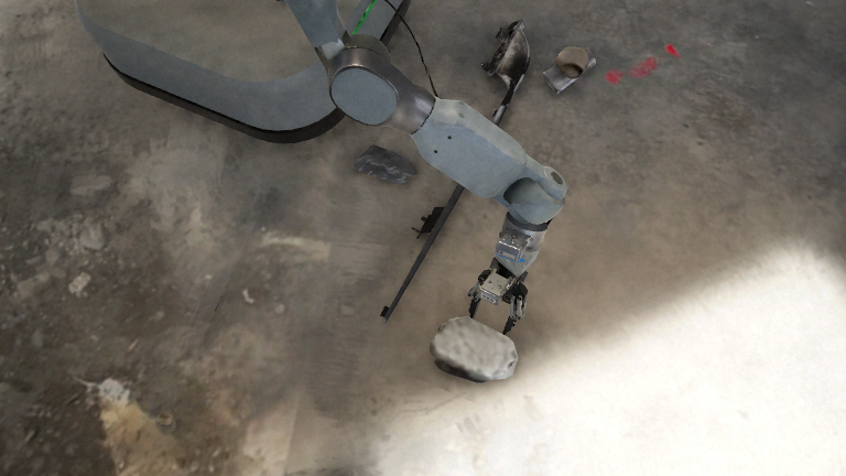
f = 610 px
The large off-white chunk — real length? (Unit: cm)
The actual length of the large off-white chunk is close to 16 cm.
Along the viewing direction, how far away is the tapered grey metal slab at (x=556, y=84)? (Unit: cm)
The camera is separated from the tapered grey metal slab at (x=556, y=84) by 139 cm.
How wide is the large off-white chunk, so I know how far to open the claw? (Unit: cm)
The breadth of the large off-white chunk is about 11 cm.
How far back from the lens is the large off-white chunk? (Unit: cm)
The estimated depth of the large off-white chunk from the camera is 114 cm.
